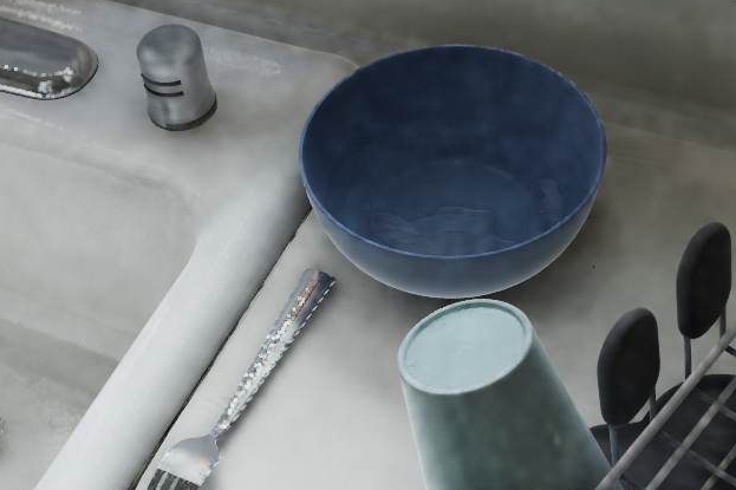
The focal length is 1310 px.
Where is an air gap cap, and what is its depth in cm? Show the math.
Pixel: (191, 98)
Endpoints: (162, 26), (188, 129)
Span in pixels = √((188 - 162)² + (129 - 26)²) = 106 px
True span ≈ 6.8 cm
Distance from the camera = focal length · true span / span in pixels = 1310 · 6.8 / 106 = 84.0 cm
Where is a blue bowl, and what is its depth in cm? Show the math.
Pixel: (419, 216)
Endpoints: (300, 171), (603, 171)
Span in pixels = 603 - 300 = 303 px
True span ≈ 16.9 cm
Distance from the camera = focal length · true span / span in pixels = 1310 · 16.9 / 303 = 73.1 cm
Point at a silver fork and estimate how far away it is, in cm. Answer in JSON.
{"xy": [194, 469], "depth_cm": 65.6}
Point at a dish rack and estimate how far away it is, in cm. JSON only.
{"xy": [627, 344], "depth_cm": 54.0}
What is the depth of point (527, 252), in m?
0.68
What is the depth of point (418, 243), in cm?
75.5
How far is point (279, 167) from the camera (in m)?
0.80
